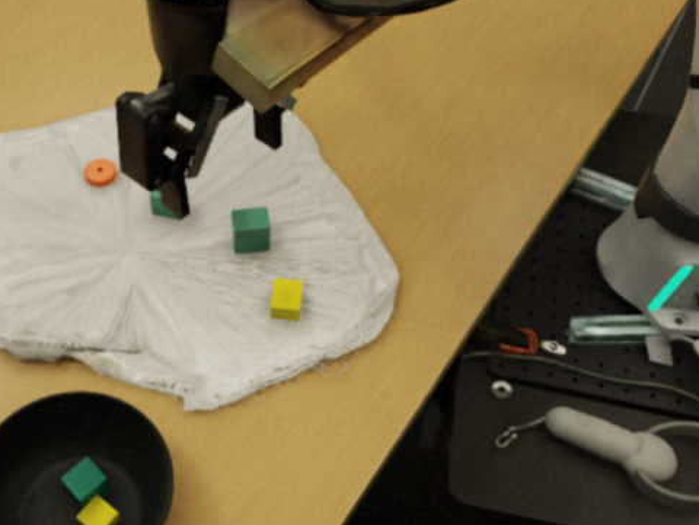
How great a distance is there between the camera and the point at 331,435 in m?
0.788

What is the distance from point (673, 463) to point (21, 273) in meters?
0.674

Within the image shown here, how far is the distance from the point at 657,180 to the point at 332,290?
1.108 feet

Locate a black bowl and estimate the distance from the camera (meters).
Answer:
(130, 452), 0.734 meters

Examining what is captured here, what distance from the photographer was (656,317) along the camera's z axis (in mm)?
958

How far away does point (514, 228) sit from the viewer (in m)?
0.956

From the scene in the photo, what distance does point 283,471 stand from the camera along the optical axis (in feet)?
2.499

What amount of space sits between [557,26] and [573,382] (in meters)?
0.491

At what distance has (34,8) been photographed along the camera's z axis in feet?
3.649

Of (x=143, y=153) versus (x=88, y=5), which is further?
(x=88, y=5)

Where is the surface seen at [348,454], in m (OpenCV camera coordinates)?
(-0.003, 0.172, 0.779)

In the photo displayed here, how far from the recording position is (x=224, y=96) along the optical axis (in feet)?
1.696

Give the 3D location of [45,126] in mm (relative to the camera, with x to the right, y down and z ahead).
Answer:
(-363, -164, 978)

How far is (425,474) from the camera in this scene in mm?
1854

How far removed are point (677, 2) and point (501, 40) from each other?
259mm

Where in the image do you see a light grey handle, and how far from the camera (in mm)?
(637,457), 876 mm

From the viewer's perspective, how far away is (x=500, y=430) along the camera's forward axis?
3.010 ft

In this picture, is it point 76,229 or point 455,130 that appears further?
point 455,130

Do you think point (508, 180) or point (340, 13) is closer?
point (340, 13)
